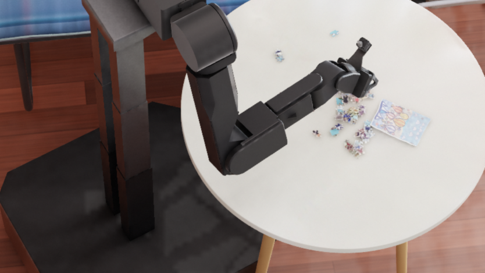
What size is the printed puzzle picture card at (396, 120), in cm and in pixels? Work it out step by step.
True size ~ 12.8 cm
Edge pixels: (376, 112), (423, 132)
Size in pixels = sqrt((423 - 376)**2 + (132 - 112)**2) = 51 px
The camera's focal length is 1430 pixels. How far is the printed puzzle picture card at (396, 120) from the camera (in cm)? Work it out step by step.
Depth = focal length * true size / size in pixels = 1430 * 12.8 / 51 = 358.9 cm
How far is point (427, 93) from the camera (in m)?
3.695
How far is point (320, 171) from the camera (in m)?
3.567
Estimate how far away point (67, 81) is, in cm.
462.2
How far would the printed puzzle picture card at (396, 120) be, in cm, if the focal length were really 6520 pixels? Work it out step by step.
Depth = focal length * true size / size in pixels = 6520 * 12.8 / 51 = 1636.4 cm
